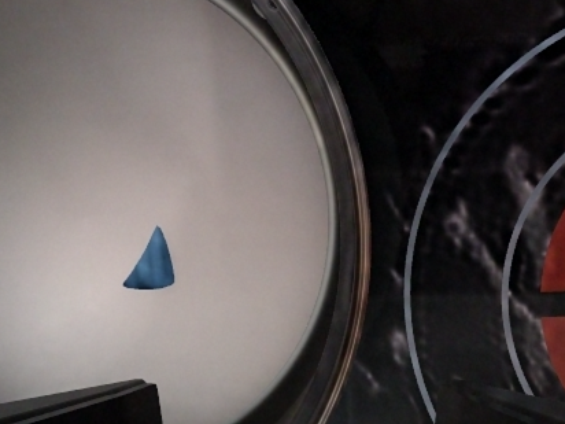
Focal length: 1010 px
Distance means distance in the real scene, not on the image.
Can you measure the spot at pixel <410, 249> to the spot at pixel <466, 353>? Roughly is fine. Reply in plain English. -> Roughly 2 cm in a straight line.
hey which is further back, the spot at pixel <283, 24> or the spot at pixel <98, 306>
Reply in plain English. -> The spot at pixel <98, 306> lies farther out.
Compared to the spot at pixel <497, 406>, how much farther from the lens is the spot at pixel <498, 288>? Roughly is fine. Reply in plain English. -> The spot at pixel <498, 288> is 7 cm farther back.
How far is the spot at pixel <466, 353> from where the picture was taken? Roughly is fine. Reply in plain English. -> I'd say 15 cm.
